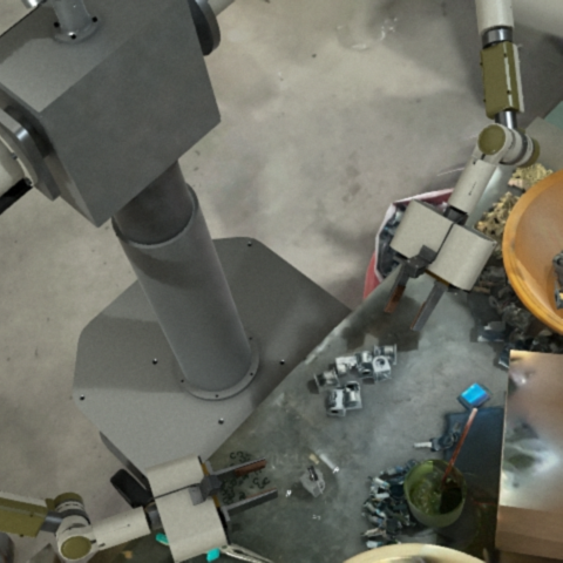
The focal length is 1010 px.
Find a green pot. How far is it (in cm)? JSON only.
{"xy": [424, 494], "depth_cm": 154.2}
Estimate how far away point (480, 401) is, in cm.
161.7
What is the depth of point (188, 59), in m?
1.476
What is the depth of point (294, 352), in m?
2.210
